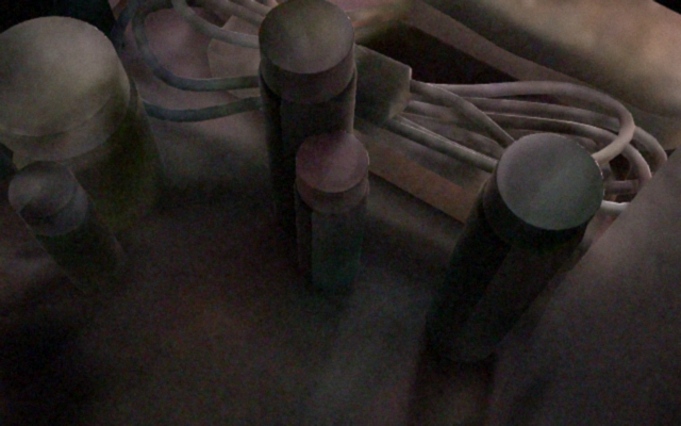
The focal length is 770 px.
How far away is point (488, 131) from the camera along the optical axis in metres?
0.325

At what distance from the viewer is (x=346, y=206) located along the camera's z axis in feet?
0.896

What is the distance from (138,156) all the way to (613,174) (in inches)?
8.09

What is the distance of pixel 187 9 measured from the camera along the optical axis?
0.344 meters

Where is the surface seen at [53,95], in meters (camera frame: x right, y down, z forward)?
(-0.106, -0.044, 0.287)

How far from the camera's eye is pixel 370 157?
0.357 meters

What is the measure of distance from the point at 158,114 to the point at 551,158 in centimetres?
18.9

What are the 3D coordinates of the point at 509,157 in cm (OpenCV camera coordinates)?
(4.7, -1.6, 21.8)

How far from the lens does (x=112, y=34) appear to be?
1.142 ft

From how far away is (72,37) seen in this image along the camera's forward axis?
11.74 inches

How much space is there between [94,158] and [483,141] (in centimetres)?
16.3

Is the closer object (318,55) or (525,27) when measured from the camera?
(318,55)

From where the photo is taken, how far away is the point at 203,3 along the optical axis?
352mm

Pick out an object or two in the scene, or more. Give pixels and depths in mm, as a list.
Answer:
- white power cord [383,92]: 326 mm
- small bottle [85,257]: 308 mm
- pink-capped bottle [337,183]: 263 mm

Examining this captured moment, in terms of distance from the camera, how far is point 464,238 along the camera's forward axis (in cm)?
25.1

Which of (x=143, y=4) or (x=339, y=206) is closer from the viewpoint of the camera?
(x=339, y=206)

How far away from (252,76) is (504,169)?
0.526ft
